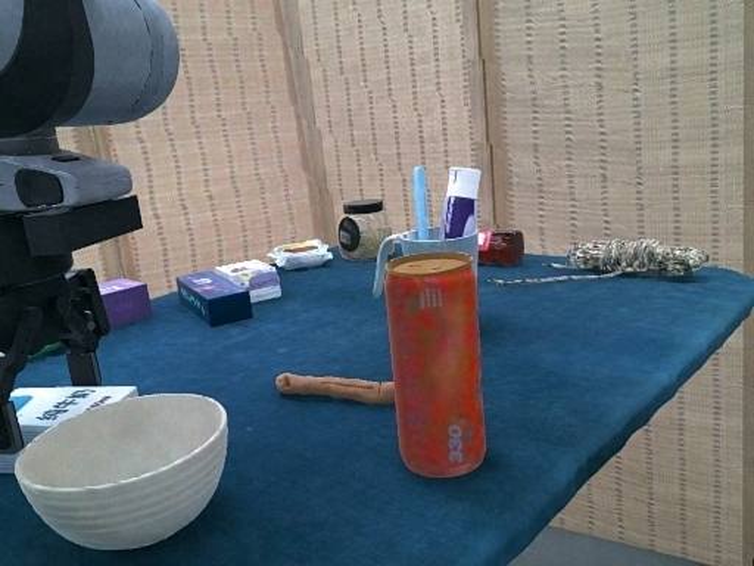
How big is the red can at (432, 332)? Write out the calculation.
Actual size ≈ 14.5 cm
Endpoints: (428, 252), (441, 477)
Size in pixels = sqrt((441 - 428)^2 + (477 - 252)^2) = 225 px
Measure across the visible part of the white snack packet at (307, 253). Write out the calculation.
Actual size ≈ 8.7 cm
Endpoints: (275, 259), (326, 250)
Size in pixels = sqrt((326 - 275)^2 + (259 - 250)^2) = 52 px
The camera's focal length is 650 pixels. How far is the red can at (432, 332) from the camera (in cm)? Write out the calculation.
Distance = focal length * actual size / size in pixels = 650 * 14.5 / 225 = 41.9 cm
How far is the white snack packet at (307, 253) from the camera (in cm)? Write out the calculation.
Distance = focal length * actual size / size in pixels = 650 * 8.7 / 52 = 108.7 cm
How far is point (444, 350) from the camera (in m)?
0.39
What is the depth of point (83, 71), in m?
0.33
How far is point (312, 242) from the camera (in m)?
1.09
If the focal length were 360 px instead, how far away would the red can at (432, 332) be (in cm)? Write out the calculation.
Distance = focal length * actual size / size in pixels = 360 * 14.5 / 225 = 23.2 cm
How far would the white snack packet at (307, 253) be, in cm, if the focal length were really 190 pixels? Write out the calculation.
Distance = focal length * actual size / size in pixels = 190 * 8.7 / 52 = 31.8 cm
